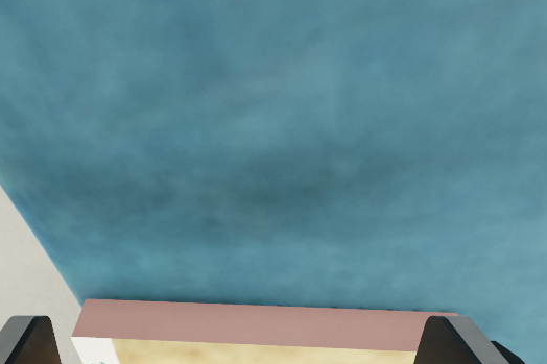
The point at column 112, row 318: left or right of the hand?
1: left 2: right
1
Gripper-to-point at column 482, row 197 alignment offset, please.
1: 8 cm to the left; 2 cm up 2: 8 cm to the right; 2 cm up
2
how far in front of the tool tip is the point at column 112, row 318, along the approach
1: 1 cm 2: 5 cm 3: 2 cm 4: 3 cm
2
how much further forward from fingertips to the point at column 482, row 197
1: 7 cm 2: 4 cm 3: 2 cm
2
